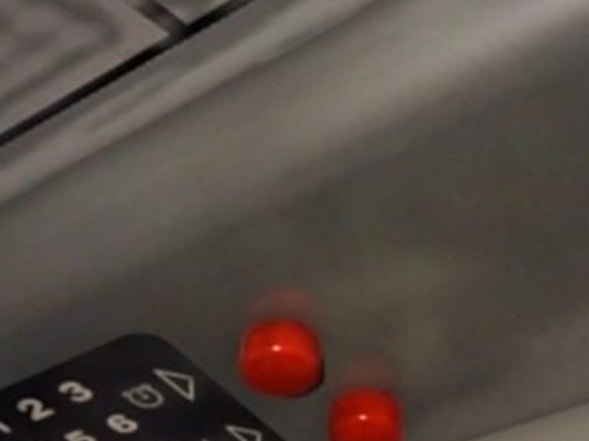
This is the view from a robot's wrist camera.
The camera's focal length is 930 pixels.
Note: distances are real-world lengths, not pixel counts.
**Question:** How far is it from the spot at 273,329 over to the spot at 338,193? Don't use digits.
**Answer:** Thirty-two millimetres

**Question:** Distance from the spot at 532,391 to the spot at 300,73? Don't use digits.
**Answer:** Eighty-two millimetres

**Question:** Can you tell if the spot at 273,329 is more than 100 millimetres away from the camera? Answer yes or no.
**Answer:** Yes

